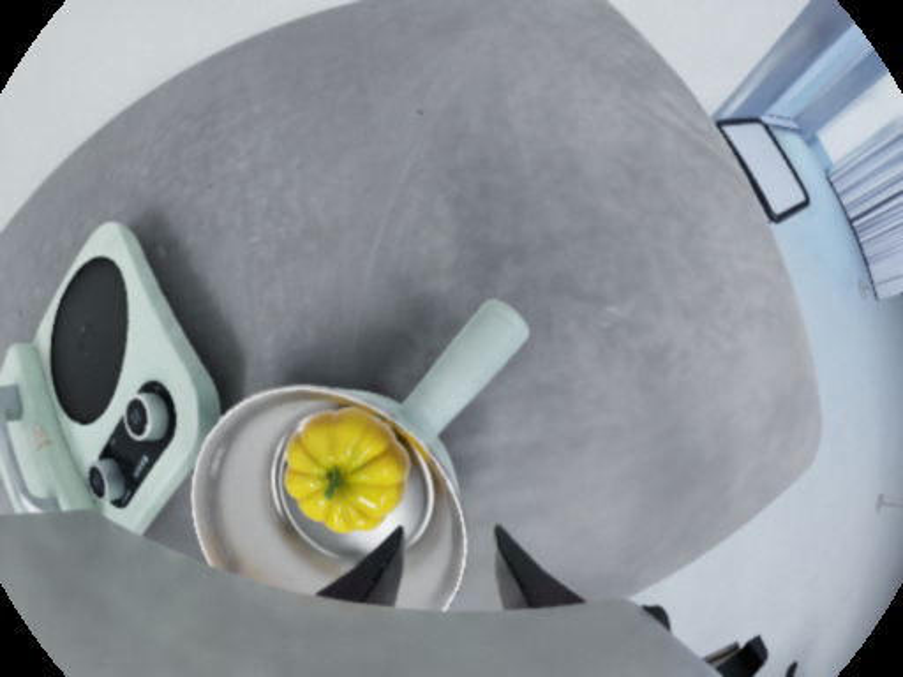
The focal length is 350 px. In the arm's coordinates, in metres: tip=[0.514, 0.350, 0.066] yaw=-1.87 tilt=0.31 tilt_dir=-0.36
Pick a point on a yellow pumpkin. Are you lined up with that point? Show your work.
Yellow pumpkin: at (358, 473)
Spot straight below the gripper: (446, 483)
Error right in the image ≈ -0.050 m
Error up in the image ≈ 0.016 m
Image right, in the arm's axes = (cos(yaw), sin(yaw)) = (cos(-1.87), sin(-1.87)) = (-0.295, -0.956)
Image up, in the arm's axes = (-sin(yaw), cos(yaw)) = (0.956, -0.295)
Move = error right × image right + error up × image up = -0.050 × (-0.295, -0.956) + 0.016 × (0.956, -0.295) = (0.030, 0.043) m
New position = tip + move = (0.514, 0.350) + (0.030, 0.043) = (0.544, 0.393) m
Length of the move = √(0.030² + 0.043²) = 0.052 m
Lined up (within 0.02 m)? 0.052 ≥ 0.02, so no
